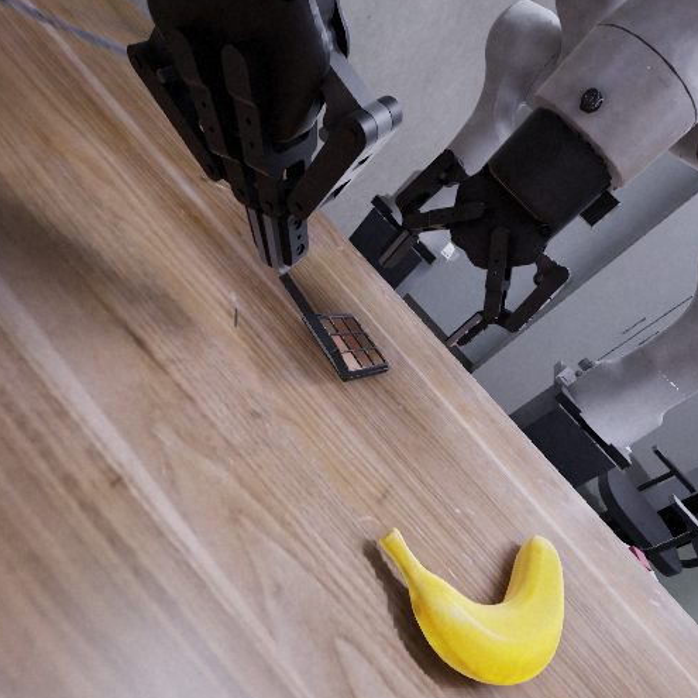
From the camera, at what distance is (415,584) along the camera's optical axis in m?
0.20

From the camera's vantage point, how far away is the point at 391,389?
1.144 feet

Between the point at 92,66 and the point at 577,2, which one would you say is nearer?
the point at 92,66

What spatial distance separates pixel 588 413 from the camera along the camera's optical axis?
25.79 inches

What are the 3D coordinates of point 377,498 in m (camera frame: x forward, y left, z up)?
(0.252, -0.020, -0.097)

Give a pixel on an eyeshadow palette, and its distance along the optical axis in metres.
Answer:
(356, 346), 0.347 metres

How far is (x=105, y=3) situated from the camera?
0.53 metres

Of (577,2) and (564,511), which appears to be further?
(577,2)

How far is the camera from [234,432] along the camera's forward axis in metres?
0.22

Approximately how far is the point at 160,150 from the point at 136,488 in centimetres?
32.4

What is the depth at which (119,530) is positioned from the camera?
0.16 metres

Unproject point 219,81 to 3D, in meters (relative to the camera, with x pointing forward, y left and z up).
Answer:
(0.153, 0.049, 0.103)

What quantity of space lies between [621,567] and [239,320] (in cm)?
46.9

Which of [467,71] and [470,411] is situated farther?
[467,71]

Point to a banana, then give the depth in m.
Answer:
[525, 645], 0.199 m

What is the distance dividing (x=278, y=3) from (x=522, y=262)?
22.4 cm

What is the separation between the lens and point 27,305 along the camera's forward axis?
0.20 m

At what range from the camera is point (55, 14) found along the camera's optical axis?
419 millimetres

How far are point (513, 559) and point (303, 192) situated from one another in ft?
1.00
